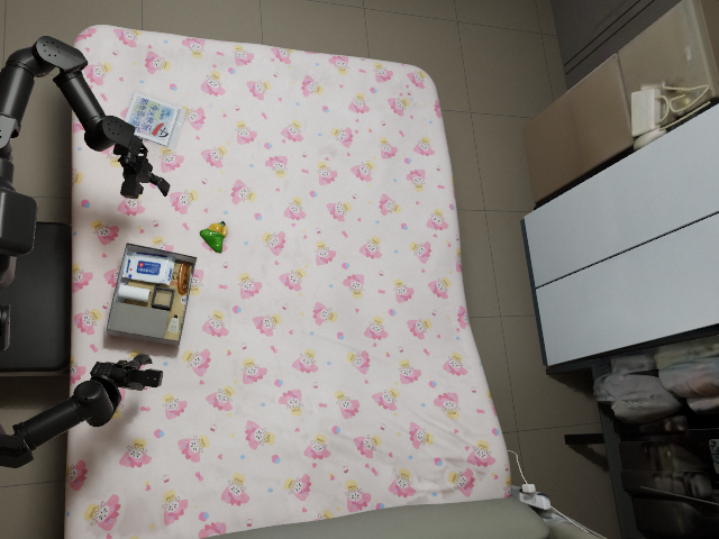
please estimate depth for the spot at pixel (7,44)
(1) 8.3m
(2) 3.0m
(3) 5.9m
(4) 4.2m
(2)
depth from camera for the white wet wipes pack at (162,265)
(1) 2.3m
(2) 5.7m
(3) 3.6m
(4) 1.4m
(1)
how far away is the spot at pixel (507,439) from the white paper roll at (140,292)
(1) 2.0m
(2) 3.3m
(1)
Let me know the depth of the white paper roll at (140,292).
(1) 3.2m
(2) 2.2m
(2)
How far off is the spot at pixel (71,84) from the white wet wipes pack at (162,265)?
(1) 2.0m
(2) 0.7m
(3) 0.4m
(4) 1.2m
(2)
